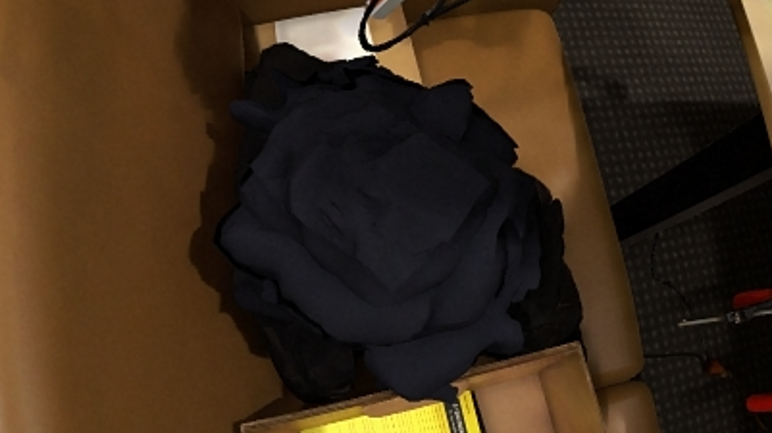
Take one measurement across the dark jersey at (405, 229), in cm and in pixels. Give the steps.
Physical size ≈ 27.1 cm
Edges: (233, 207), (540, 247)
Size in the image = √((540 - 233)² + (247 - 207)²) = 310 px
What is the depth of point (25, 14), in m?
0.380
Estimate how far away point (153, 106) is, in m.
0.507
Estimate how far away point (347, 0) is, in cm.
81.1
